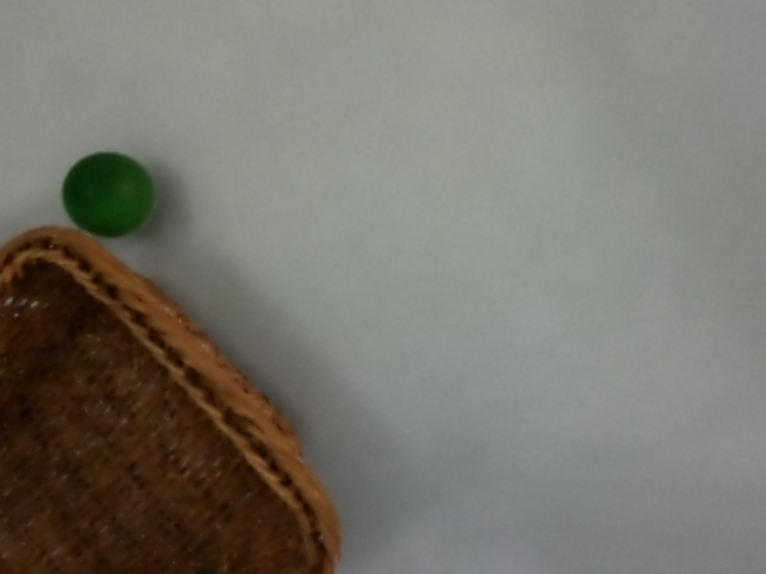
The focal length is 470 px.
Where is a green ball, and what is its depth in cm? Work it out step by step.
Pixel: (109, 192)
Edge pixels: (109, 151), (109, 238)
Span in the image = 238 - 151 = 87 px
Real span ≈ 4.3 cm
Distance from the camera = focal length · real span / span in the image = 470 · 4.3 / 87 = 23.2 cm
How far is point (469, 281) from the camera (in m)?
0.229
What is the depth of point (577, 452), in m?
0.222
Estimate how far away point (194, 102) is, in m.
0.256
